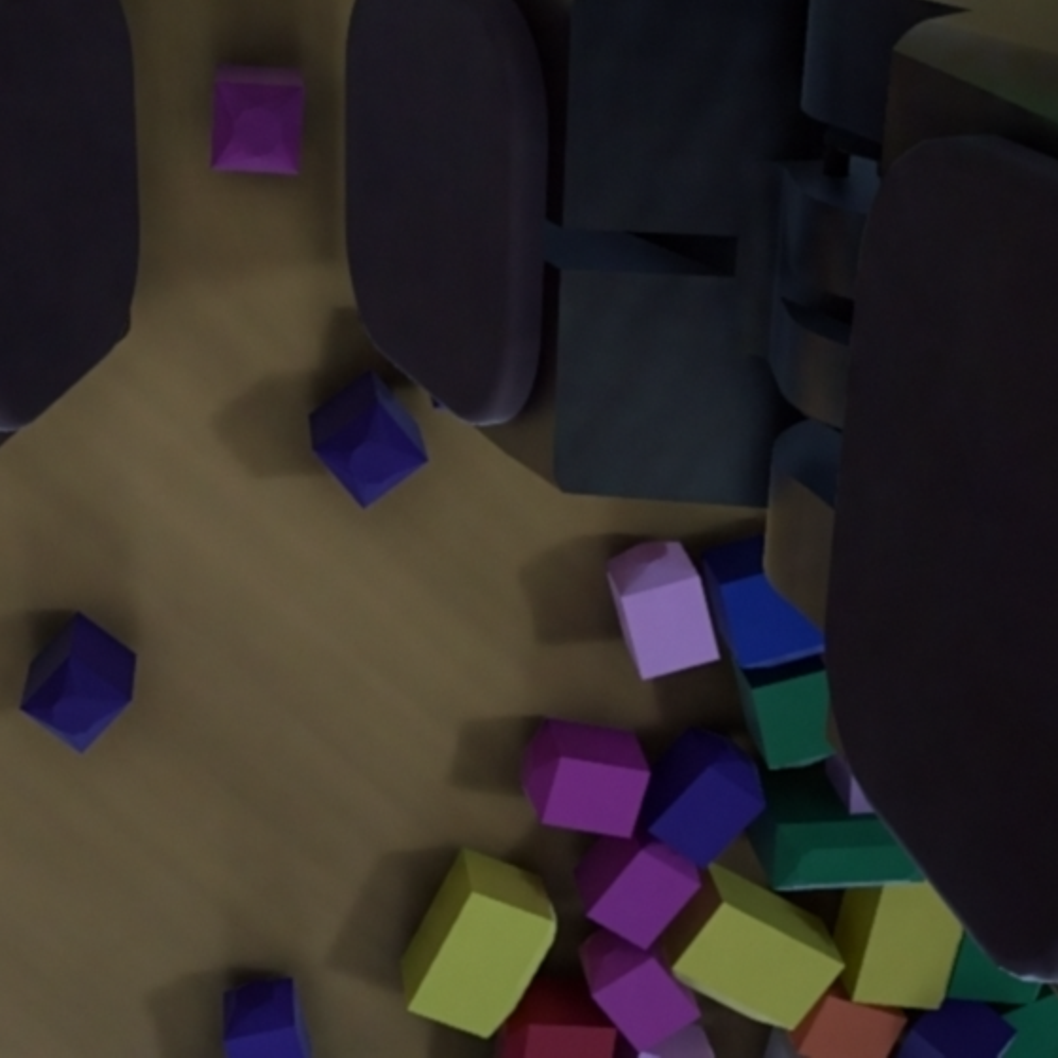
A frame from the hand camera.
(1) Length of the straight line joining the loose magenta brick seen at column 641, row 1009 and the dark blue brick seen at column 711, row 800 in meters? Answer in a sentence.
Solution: The vector from the loose magenta brick seen at column 641, row 1009 to the dark blue brick seen at column 711, row 800 has a length of 0.027 m.
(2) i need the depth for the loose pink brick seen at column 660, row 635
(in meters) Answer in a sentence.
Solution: In this image, the depth of the loose pink brick seen at column 660, row 635 is roughly 0.174 m.
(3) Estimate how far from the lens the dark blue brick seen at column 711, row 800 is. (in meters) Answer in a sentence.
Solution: The z-distance from the camera to the dark blue brick seen at column 711, row 800 is 0.180 m.
